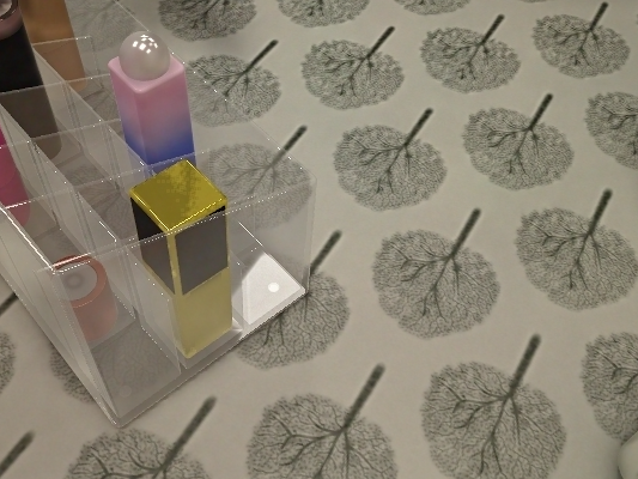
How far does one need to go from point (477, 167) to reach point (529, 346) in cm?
9.1

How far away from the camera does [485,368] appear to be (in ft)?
0.896

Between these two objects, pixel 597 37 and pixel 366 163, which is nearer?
pixel 366 163

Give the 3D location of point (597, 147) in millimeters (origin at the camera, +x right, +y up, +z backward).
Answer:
(129, 42, -344)

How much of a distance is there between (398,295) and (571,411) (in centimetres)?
7.5

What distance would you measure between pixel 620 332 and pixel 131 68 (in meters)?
0.206

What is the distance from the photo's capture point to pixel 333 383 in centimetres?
26.6

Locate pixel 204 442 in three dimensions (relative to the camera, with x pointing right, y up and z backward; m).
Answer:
(-0.039, -0.069, -0.250)

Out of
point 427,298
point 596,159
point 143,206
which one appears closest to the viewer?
point 143,206

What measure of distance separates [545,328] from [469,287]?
3.2cm

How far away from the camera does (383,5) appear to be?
1.310 ft

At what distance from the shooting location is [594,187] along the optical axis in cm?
32.9

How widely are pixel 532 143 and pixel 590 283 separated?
0.078 metres

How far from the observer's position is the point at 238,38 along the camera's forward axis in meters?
0.376

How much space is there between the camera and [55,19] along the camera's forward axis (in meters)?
0.306

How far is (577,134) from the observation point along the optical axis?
0.348 m

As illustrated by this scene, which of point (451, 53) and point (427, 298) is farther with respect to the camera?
point (451, 53)

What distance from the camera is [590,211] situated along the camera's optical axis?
1.053 feet

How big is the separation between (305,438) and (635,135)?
216 mm

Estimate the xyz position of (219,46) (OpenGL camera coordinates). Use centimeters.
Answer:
(-5.0, 9.8, -37.2)

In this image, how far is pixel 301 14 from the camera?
391mm

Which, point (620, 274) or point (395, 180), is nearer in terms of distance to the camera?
point (620, 274)

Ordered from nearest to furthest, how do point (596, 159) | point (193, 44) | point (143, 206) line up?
point (143, 206)
point (596, 159)
point (193, 44)
